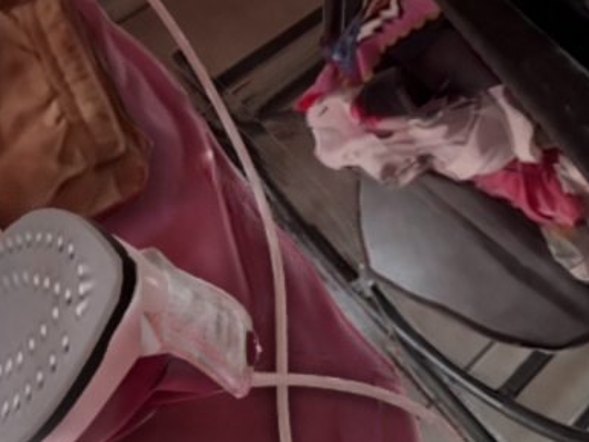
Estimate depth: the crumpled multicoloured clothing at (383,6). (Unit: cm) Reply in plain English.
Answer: The camera is 86 cm from the crumpled multicoloured clothing at (383,6).
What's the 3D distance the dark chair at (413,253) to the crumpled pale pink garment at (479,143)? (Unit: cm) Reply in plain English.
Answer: Close to 17 cm.
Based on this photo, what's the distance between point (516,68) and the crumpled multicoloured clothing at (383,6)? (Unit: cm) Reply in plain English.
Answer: Just about 16 cm.
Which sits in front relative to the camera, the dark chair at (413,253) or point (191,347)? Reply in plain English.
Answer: Looks like point (191,347).
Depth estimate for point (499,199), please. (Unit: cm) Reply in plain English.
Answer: Around 90 cm.
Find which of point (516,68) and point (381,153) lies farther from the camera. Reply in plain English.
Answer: It would be point (381,153).
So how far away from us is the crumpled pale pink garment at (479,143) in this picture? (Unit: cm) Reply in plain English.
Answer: Its depth is about 88 cm.
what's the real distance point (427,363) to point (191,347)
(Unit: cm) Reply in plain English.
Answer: The distance is about 86 cm.
